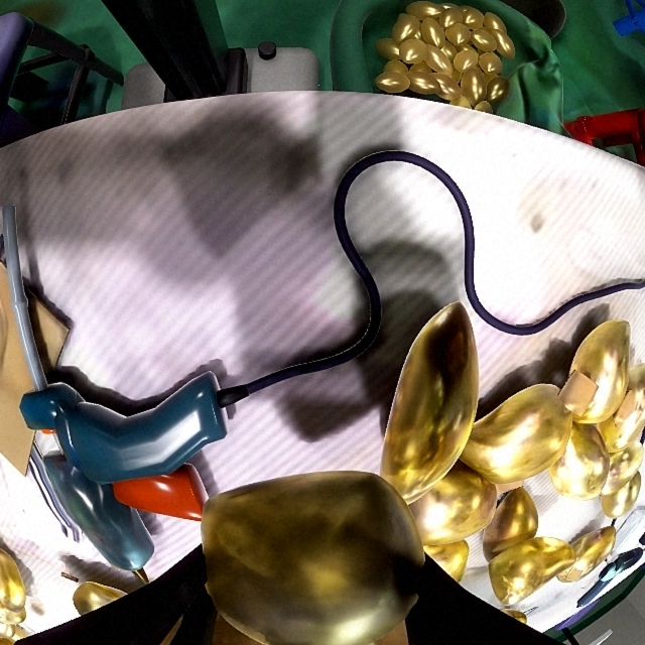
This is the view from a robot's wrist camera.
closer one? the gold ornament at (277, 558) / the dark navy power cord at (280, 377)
The closer one is the gold ornament.
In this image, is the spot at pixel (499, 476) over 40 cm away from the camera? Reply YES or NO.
NO
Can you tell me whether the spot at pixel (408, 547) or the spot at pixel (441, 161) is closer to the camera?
The spot at pixel (408, 547) is closer to the camera.
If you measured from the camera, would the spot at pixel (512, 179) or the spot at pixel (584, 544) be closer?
The spot at pixel (512, 179), by the look of it.
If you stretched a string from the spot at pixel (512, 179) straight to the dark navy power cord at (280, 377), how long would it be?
17.6 cm
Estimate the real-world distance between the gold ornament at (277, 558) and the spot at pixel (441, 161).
Best guess: 18.7 cm.
